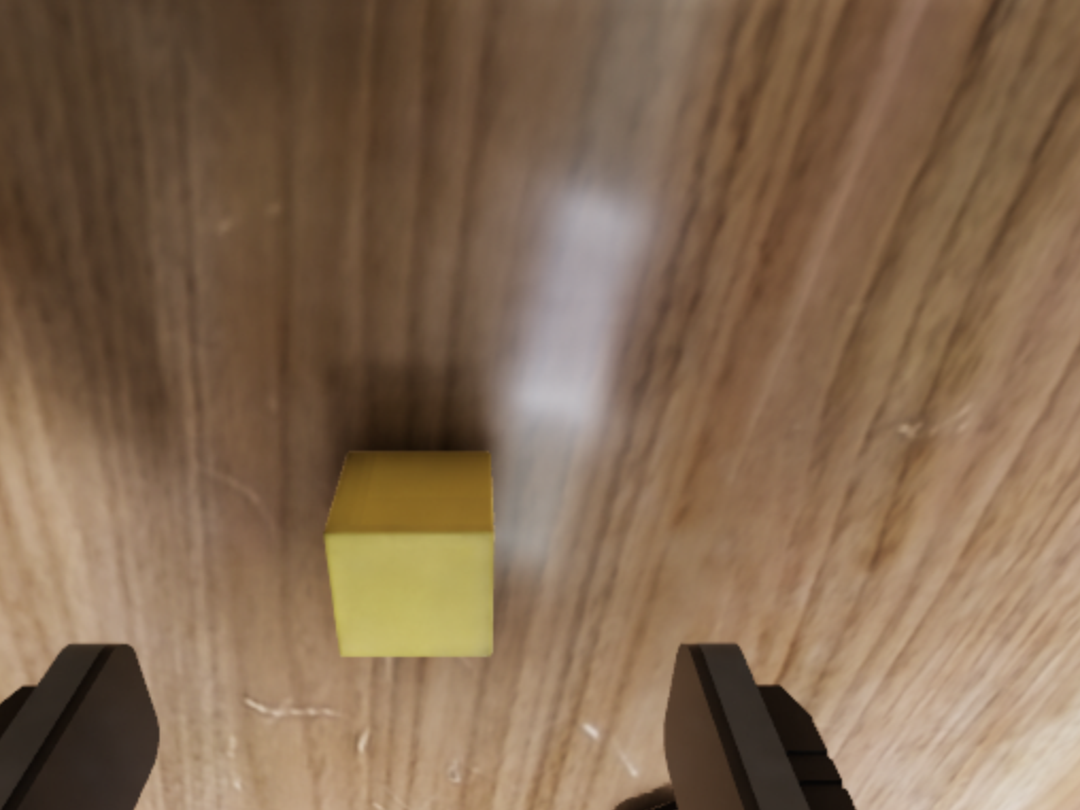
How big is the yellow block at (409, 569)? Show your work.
Actual size ≈ 3.6 cm
Edges: (409, 450), (409, 656)
Size in pixels = 656 − 450 = 206 px
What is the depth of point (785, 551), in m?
0.149
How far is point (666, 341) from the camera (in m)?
0.125
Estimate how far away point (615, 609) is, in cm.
15.6
